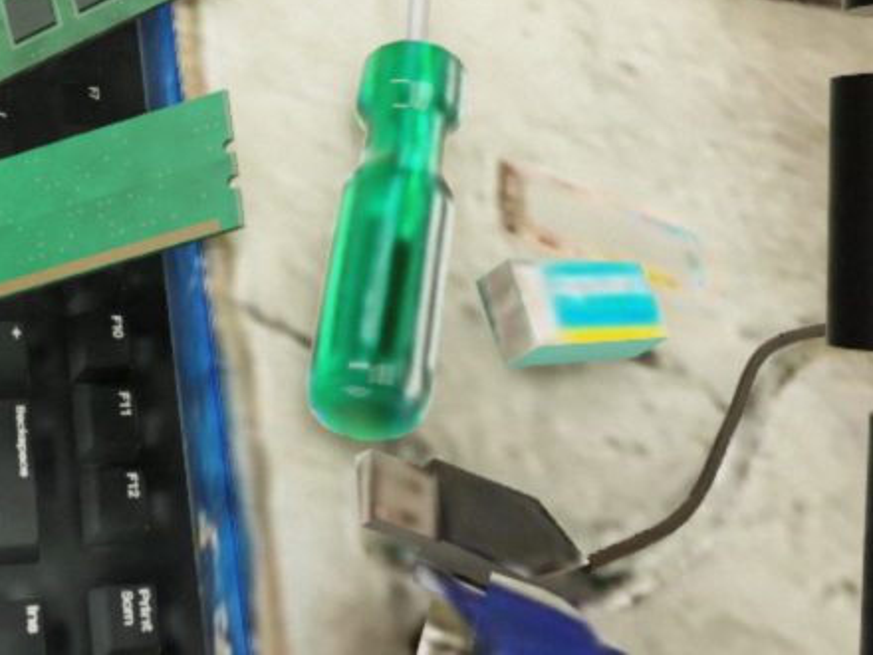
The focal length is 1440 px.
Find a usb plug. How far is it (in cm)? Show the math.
Pixel: (395, 491)
Edge pixels: (357, 480), (576, 568)
Size in pixels = √((576 − 357)² + (568 − 480)²) = 236 px
Real size ≈ 4.4 cm
Distance = focal length × real size / size in pixels = 1440 × 4.4 / 236 = 26.8 cm
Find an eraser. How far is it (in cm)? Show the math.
Pixel: (536, 302)
Edge pixels: (569, 260), (577, 360)
Size in pixels = √((577 − 569)² + (360 − 260)²) = 100 px
Real size ≈ 2.1 cm
Distance = focal length × real size / size in pixels = 1440 × 2.1 / 100 = 30.2 cm
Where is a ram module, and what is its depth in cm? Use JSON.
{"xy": [143, 199], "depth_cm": 27.0}
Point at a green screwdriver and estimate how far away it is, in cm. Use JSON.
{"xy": [379, 227], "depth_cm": 26.5}
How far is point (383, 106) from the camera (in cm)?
28.7
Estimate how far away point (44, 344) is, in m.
0.333
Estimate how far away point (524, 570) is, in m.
0.254
